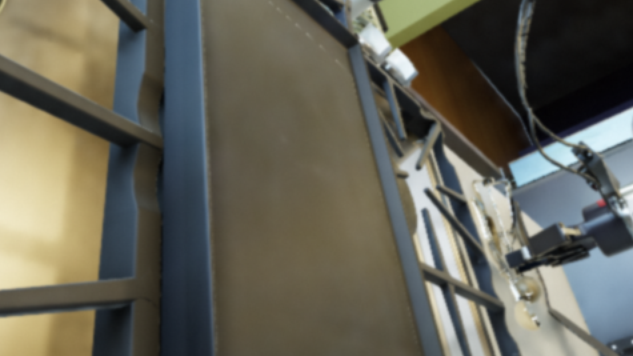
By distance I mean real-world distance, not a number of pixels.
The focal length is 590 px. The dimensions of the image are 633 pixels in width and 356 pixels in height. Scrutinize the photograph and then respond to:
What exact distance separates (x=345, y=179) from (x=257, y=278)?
0.146 m

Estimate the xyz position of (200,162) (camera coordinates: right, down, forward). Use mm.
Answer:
(-54, -9, 276)

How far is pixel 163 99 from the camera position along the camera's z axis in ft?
1.077

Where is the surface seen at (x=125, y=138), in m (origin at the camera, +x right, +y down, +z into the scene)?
(-0.093, -0.021, 0.290)

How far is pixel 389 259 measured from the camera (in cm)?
42.4

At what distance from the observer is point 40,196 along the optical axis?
0.325 metres

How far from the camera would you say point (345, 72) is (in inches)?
20.20

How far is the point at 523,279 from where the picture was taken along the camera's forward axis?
898mm

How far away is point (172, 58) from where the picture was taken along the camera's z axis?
1.071 ft

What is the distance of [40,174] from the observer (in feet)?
1.083

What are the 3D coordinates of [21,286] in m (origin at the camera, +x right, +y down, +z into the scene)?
(-0.143, 0.050, 0.298)

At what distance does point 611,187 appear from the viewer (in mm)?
820

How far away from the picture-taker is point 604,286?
1.239 metres
